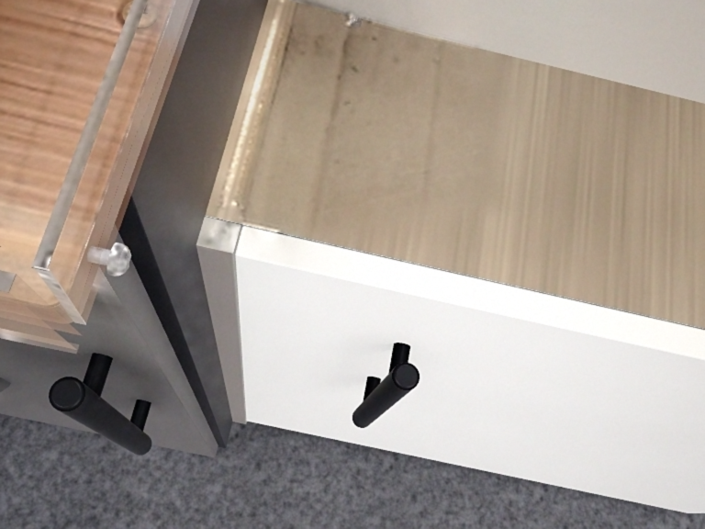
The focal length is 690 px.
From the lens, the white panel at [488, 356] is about 12 in away.
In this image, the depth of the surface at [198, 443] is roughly 21 in.
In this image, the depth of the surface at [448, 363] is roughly 13 in.
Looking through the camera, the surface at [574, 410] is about 15 in away.
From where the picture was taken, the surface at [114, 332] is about 9 in away.
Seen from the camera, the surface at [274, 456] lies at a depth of 27 in.
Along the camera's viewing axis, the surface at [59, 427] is 27 in out.
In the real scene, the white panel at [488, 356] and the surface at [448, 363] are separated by 1 in, point to point.
